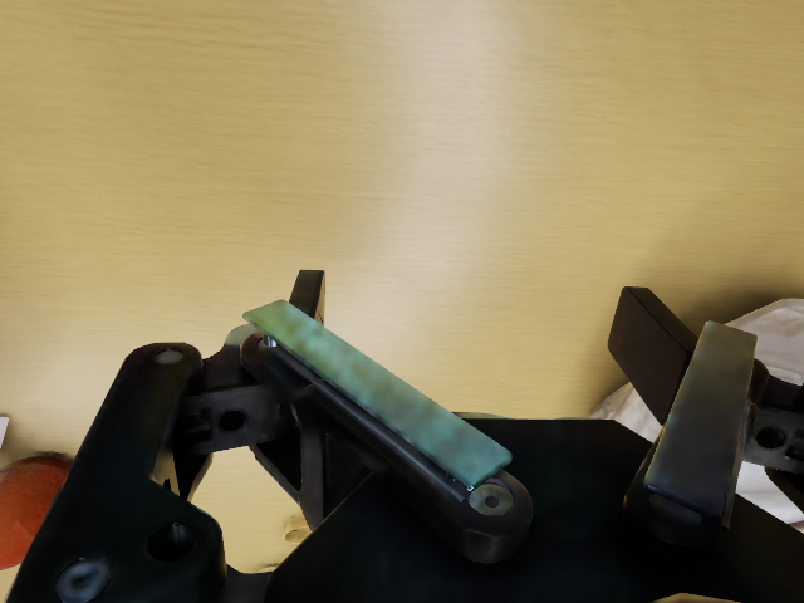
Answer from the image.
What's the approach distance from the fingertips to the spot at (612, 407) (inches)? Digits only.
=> 7.7
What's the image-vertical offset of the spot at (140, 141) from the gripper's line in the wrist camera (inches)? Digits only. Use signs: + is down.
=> -0.3
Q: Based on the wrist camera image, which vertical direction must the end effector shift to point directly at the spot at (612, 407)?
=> down
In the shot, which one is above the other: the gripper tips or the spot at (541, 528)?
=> the gripper tips
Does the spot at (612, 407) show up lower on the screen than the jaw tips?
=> yes
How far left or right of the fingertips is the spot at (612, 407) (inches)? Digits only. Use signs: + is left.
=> -6.2
